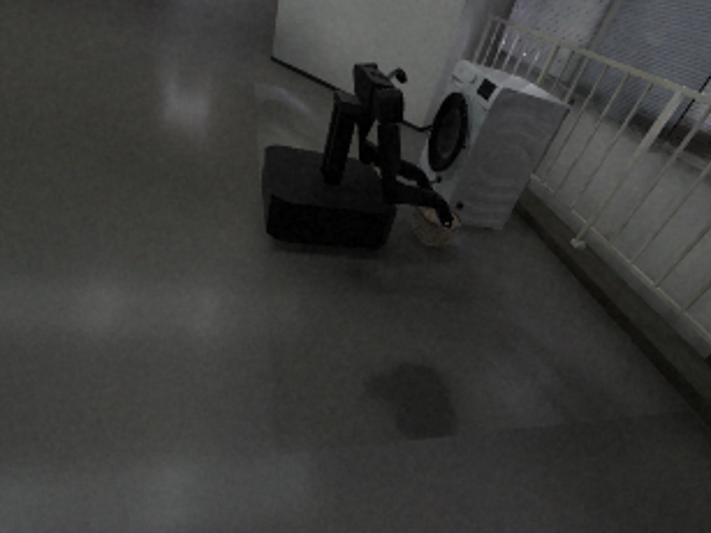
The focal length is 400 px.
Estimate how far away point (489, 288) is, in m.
2.14
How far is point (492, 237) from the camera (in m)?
2.64
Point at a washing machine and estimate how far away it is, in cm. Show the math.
Location: (478, 168)
Opposite edges: (435, 117), (532, 173)
Size in the image = √((532 − 435)² + (173 − 117)²) = 112 px
Physical size ≈ 72.6 cm
Depth = focal length × physical size / size in the image = 400 × 72.6 / 112 = 259.3 cm
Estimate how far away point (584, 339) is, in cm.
203.8
